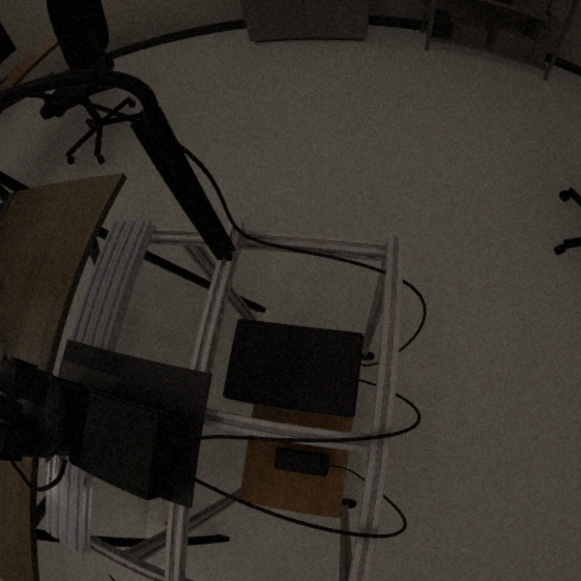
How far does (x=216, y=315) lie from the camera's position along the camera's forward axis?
0.377 meters

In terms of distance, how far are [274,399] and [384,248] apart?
1.100 feet

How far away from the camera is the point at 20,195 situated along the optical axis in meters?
0.585

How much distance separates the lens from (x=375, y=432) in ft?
0.982

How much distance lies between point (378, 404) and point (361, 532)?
14.0 cm

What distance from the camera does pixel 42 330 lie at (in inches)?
16.30

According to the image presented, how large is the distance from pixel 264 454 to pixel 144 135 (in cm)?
80.9

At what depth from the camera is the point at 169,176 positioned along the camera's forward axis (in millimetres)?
268

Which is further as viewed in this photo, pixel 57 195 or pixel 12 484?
pixel 57 195

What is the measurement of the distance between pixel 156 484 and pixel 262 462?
1.994 feet

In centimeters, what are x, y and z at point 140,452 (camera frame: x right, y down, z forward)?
(-14.5, 14.9, 25.8)

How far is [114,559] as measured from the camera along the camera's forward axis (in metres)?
0.289

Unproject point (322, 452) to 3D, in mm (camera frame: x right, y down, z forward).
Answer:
(78, 427, 782)

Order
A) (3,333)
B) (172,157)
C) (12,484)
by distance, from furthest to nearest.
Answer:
(3,333) → (12,484) → (172,157)

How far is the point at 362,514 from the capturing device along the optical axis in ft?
0.875

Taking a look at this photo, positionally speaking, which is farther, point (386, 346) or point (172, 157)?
point (386, 346)

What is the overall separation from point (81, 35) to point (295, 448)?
2096 mm

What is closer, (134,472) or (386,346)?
(134,472)

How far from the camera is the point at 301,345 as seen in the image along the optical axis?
1.968 ft

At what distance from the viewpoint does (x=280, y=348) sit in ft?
1.981

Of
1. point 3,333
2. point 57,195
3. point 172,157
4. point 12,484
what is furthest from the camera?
point 57,195

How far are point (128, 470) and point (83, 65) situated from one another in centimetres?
191.6

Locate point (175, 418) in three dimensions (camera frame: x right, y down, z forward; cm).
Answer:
(-11.9, 12.8, 29.8)
